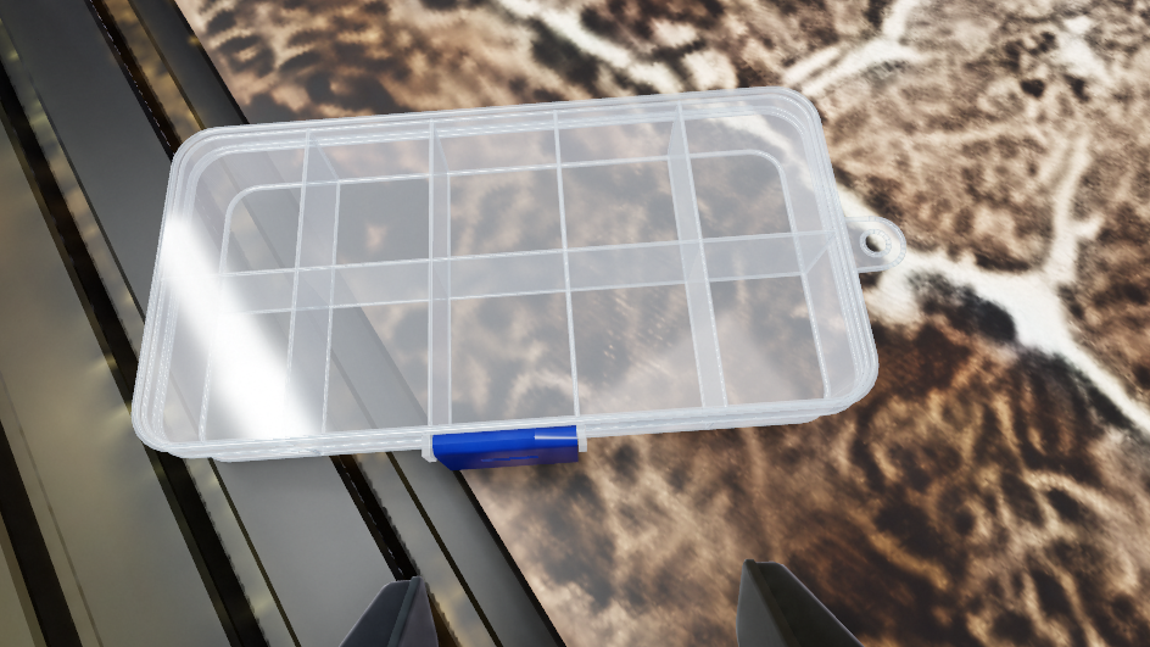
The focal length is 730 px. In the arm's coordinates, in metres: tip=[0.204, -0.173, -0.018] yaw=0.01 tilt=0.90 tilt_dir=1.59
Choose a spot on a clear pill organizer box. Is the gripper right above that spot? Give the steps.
Clear pill organizer box: pixel (522, 272)
Where the gripper would land: (584, 596)
Gap right in the picture ≈ -0.007 m
Gap up in the picture ≈ 0.055 m
Picture right, in the arm's axes = (cos(yaw), sin(yaw)) = (cos(0.01), sin(0.01)) = (1.000, 0.010)
Picture up, in the arm's axes = (-sin(yaw), cos(yaw)) = (-0.010, 1.000)
Move = gap right × picture right + gap up × picture up = -0.007 × (1.000, 0.010) + 0.055 × (-0.010, 1.000) = (-0.008, 0.055) m
New position = tip + move = (0.204, -0.173) + (-0.008, 0.055) = (0.196, -0.118) m
Distance to move = √((-0.008)² + 0.055²) = 0.056 m
Lined up (within 0.02 m)? 0.056 ≥ 0.02, so no
